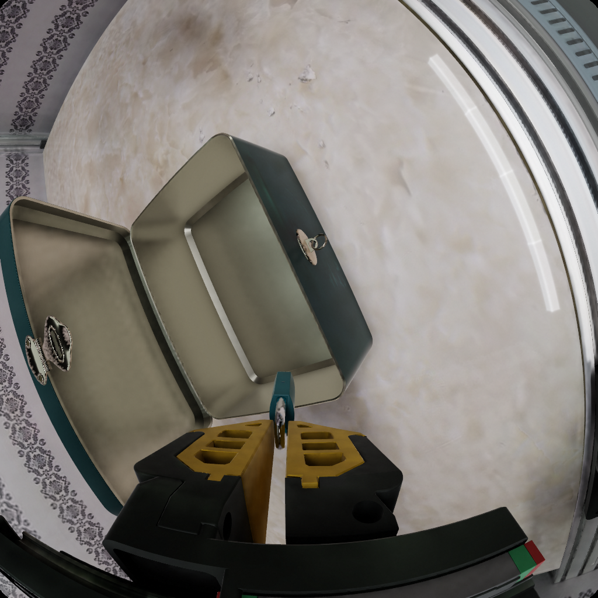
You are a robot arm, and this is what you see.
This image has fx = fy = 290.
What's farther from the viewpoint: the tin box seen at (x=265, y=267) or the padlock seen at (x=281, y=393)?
the tin box

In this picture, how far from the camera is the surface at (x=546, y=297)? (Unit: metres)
0.142 m

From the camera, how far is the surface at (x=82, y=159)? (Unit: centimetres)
34.9 cm

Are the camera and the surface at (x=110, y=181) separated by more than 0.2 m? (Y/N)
Y

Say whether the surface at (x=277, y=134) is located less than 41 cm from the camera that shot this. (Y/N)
Y

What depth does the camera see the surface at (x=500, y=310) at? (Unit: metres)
0.160 m

